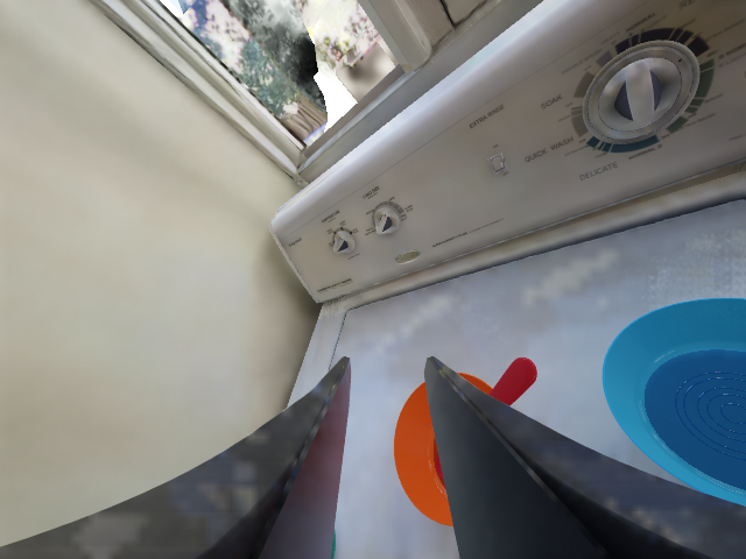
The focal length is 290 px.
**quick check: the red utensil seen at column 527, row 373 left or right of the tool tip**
right

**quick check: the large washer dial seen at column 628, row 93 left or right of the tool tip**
right

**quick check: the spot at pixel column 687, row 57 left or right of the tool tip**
right

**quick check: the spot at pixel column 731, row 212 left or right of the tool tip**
right

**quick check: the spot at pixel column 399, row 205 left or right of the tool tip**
right

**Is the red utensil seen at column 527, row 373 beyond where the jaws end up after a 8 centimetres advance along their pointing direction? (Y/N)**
N

